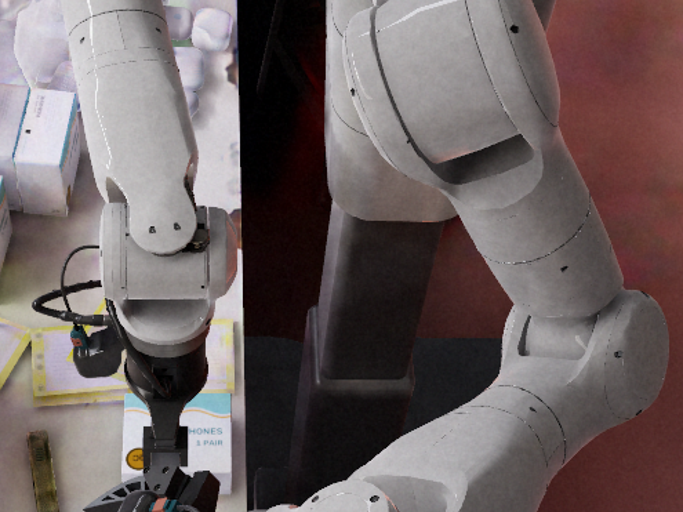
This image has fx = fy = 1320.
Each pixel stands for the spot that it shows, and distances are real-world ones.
Euclidean distance point (x=344, y=362) to point (x=117, y=119): 49.6 cm.
point (x=117, y=119) range from camera: 105.6 cm.
point (x=421, y=382) camera distance: 218.2 cm.
point (x=264, y=382) distance to camera: 215.0 cm.
point (x=344, y=362)-point (x=570, y=222) closer to camera: Point (x=570, y=222).
measured depth of point (x=166, y=163): 104.7 cm.
point (x=369, y=189) z distance from camera: 118.6 cm.
